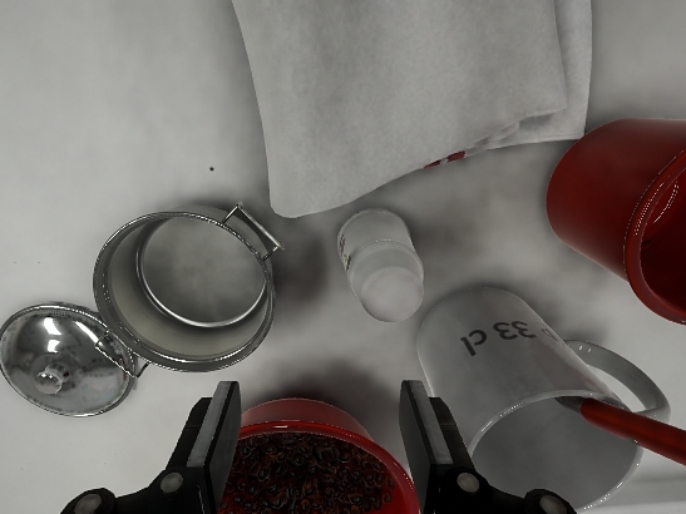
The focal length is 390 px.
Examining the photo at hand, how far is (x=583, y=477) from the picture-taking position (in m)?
0.212

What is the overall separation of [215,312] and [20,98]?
16.5 centimetres

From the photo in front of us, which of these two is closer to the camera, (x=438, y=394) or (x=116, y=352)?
(x=438, y=394)

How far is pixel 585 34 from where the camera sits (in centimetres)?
20.2

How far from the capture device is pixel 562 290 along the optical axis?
0.875ft

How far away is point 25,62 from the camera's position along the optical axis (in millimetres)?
196

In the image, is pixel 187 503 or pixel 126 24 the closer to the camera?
pixel 187 503

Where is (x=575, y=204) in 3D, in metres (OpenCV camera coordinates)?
(0.119, -0.027, 0.208)

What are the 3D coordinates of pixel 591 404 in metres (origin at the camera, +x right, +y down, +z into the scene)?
(0.106, 0.063, 0.176)

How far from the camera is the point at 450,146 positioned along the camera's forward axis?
0.671ft

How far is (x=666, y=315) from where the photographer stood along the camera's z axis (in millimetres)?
178

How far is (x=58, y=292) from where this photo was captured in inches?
9.77

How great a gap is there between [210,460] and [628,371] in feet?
0.796

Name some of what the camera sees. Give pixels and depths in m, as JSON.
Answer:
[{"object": "red handled utensil", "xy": [633, 426], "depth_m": 0.158}, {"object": "white container", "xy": [386, 256], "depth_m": 0.183}, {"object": "silver pot", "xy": [171, 287], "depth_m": 0.248}]

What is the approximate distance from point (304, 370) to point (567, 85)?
0.777ft

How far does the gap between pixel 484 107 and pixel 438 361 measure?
14.0 cm

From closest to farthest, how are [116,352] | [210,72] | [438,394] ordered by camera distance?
[210,72] < [438,394] < [116,352]

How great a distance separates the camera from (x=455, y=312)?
0.244 m
